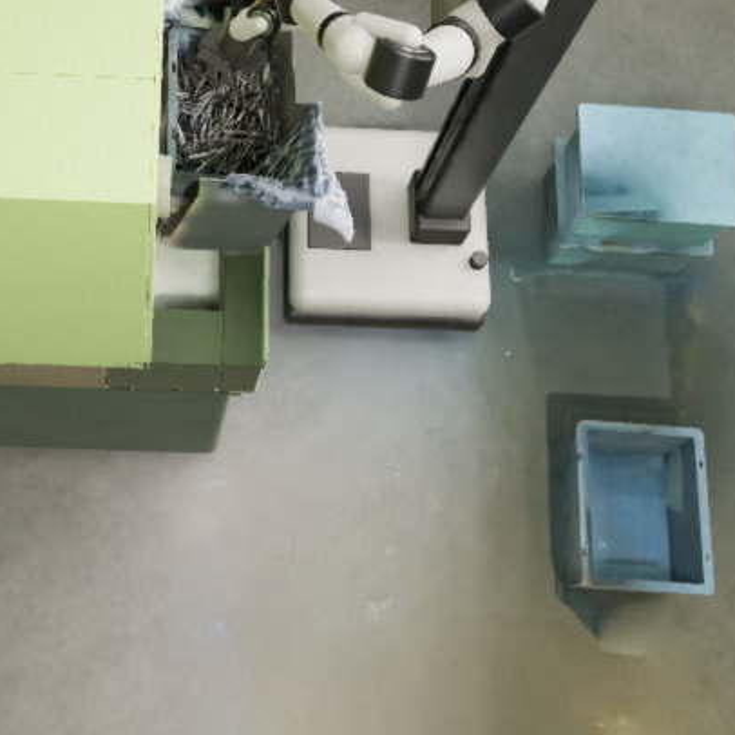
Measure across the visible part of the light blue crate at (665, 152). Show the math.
Real size ≈ 31.2 cm
Opposite edges: (652, 242), (661, 109)
Apparent size = sqrt((661 - 652)^2 + (242 - 109)^2) = 133 px
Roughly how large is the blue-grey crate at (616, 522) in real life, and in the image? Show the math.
Real size ≈ 38.2 cm
Opposite edges: (639, 423), (639, 591)
Apparent size = 591 - 423 = 168 px
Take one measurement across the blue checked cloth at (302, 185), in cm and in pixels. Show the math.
Real size ≈ 20.2 cm
Opposite edges: (274, 150), (348, 242)
Apparent size = sqrt((348 - 274)^2 + (242 - 150)^2) = 118 px
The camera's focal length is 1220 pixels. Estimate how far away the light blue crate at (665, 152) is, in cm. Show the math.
Depth = focal length * real size / apparent size = 1220 * 31.2 / 133 = 286.2 cm
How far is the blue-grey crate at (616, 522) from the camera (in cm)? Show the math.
Depth = focal length * real size / apparent size = 1220 * 38.2 / 168 = 277.4 cm
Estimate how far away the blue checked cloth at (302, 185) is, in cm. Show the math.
Depth = focal length * real size / apparent size = 1220 * 20.2 / 118 = 208.8 cm
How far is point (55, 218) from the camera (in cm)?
154.9
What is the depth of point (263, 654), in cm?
276.0
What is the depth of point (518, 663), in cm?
278.0
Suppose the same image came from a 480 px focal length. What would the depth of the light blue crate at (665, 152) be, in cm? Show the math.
Depth = focal length * real size / apparent size = 480 * 31.2 / 133 = 112.6 cm
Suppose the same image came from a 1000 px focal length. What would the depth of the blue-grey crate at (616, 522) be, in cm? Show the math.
Depth = focal length * real size / apparent size = 1000 * 38.2 / 168 = 227.4 cm
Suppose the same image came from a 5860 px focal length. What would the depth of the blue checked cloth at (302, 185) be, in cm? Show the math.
Depth = focal length * real size / apparent size = 5860 * 20.2 / 118 = 1003.2 cm
